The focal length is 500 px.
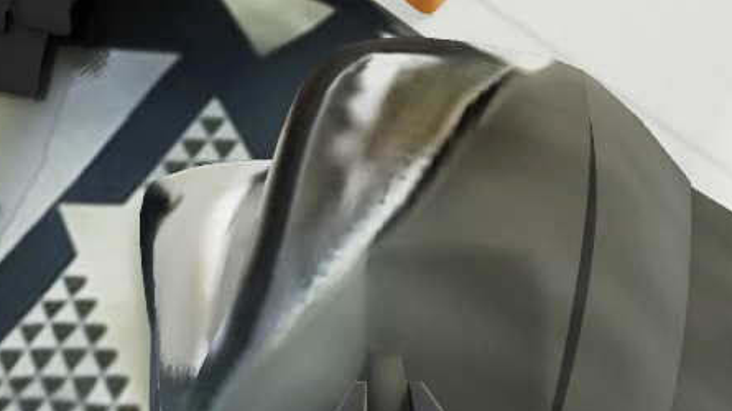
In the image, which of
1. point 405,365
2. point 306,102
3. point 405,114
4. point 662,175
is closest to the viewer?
point 405,365

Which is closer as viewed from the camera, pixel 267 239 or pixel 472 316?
pixel 472 316

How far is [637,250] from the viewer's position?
15.8cm

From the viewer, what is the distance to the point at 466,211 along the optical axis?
13.4 centimetres

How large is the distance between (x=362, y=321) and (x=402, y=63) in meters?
0.08

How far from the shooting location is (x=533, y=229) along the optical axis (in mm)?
136

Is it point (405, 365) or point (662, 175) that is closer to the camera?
point (405, 365)

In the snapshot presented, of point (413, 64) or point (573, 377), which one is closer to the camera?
point (573, 377)

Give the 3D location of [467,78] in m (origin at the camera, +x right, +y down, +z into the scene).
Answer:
(0.031, -0.039, 0.154)

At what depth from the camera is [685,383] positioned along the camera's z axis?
190 mm

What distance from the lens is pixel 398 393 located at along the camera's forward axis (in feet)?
0.35

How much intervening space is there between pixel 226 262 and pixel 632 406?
17.9cm

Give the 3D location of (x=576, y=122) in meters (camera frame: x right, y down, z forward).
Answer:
(0.065, -0.026, 0.154)

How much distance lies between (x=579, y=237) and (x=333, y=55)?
0.326 feet

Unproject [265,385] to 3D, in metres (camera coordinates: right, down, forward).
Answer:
(-0.026, 0.047, 0.131)

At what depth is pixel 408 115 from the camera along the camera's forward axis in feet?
0.47

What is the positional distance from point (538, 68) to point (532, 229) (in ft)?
0.20

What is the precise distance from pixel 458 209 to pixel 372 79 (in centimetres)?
4.8

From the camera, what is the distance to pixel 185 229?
0.846 ft

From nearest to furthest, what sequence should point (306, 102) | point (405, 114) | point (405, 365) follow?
point (405, 365)
point (405, 114)
point (306, 102)

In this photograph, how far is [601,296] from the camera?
0.460ft

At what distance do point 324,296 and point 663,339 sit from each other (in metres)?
0.12

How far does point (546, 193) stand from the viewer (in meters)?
0.14
